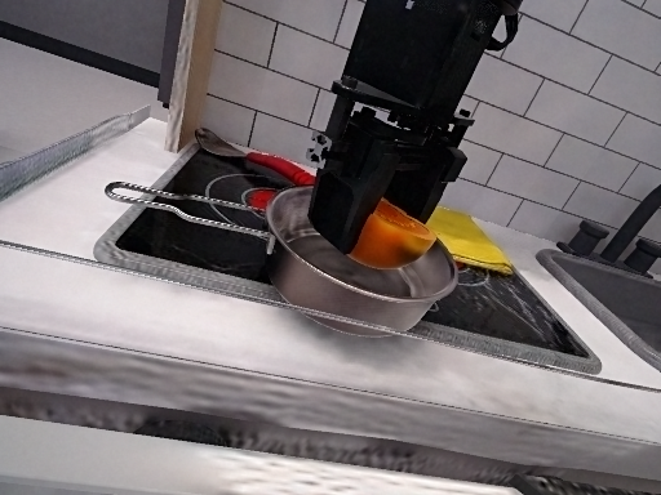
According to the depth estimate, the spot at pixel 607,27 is 34cm from the camera.
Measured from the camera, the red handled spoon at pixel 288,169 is 29cm away.
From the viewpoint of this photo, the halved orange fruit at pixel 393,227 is 15cm away.
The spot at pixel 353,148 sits 14cm from the camera.
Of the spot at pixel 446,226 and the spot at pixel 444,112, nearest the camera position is the spot at pixel 444,112.
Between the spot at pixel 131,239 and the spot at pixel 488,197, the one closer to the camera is the spot at pixel 131,239.
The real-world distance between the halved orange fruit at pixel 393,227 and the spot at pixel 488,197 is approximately 30cm.
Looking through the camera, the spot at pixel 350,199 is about 16cm away.
